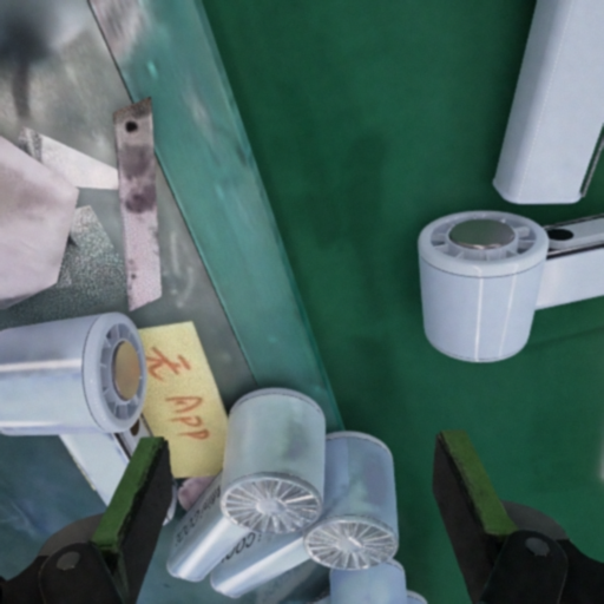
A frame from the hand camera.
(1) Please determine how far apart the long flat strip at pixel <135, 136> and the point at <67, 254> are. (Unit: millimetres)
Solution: 72 millimeters
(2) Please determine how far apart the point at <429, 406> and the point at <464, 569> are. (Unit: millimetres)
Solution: 218 millimeters
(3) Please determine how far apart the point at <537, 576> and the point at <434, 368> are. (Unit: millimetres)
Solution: 225 millimeters
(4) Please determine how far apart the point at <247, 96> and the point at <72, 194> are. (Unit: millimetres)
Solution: 93 millimeters
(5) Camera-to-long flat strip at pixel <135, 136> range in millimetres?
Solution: 210 millimeters
